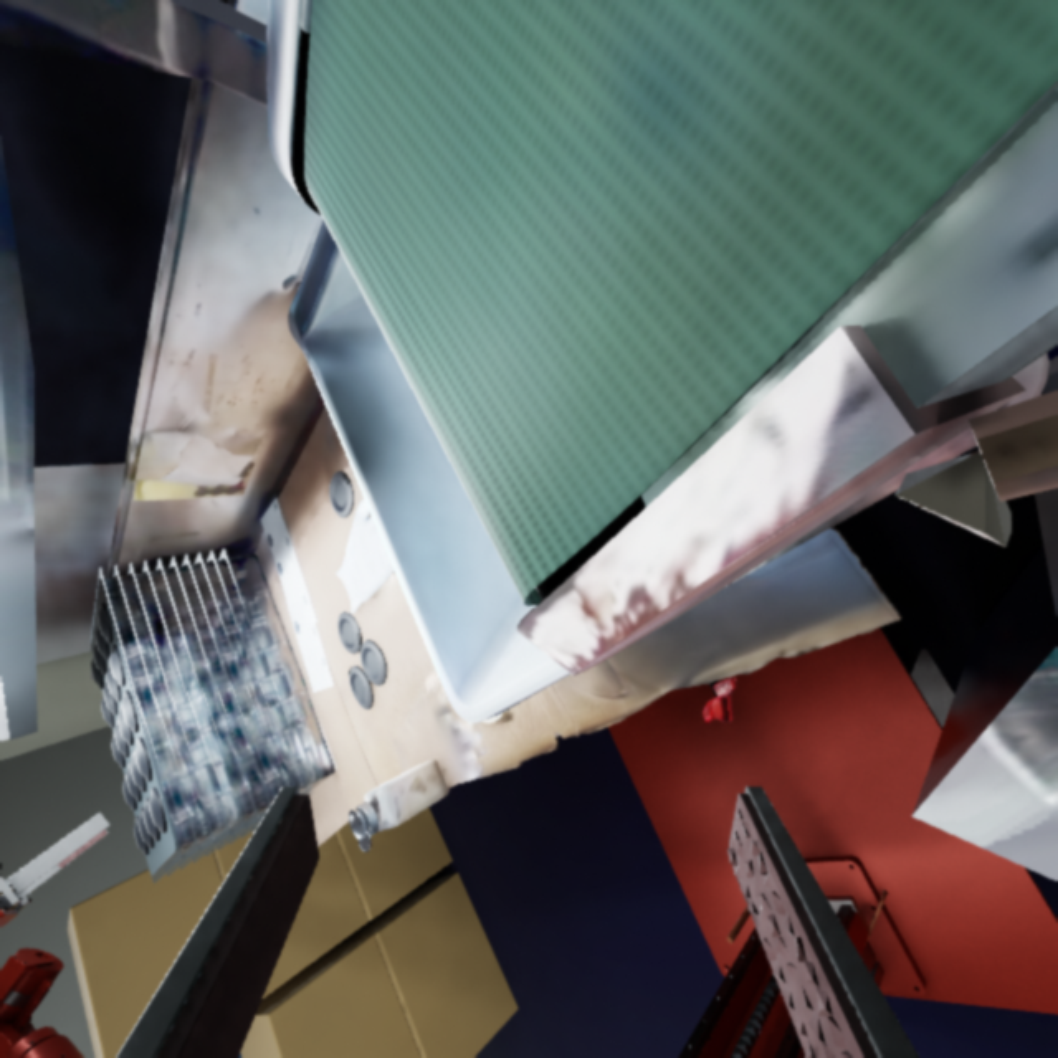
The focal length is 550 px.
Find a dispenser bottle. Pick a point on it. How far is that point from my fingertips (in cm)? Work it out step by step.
Where the fingertips would meet: at (522, 825), depth: about 12.5 cm
Dispenser bottle: at (419, 795), depth: about 67.1 cm
Forward = object depth - fingertip depth = 67.1 - 12.5 = 54.6 cm
Right of the fingertips: about -13.3 cm
Down from the fingertips: about 26.0 cm
Total distance = sqrt(forward^2 + right^2 + down^2) = sqrt(54.6^2 + (-13.3)^2 + 26.0^2) = 61.9 cm
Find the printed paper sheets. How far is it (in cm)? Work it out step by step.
Location: (281, 539)
Edge pixels: (269, 506), (325, 689)
Size in the image = sqrt((325 - 269)^2 + (689 - 506)^2) = 191 px
True size: about 33.3 cm
Distance = focal length * true size / size in the image = 550 * 33.3 / 191 = 95.9 cm
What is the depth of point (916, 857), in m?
0.777
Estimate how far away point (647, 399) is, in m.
0.196
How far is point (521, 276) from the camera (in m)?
0.224
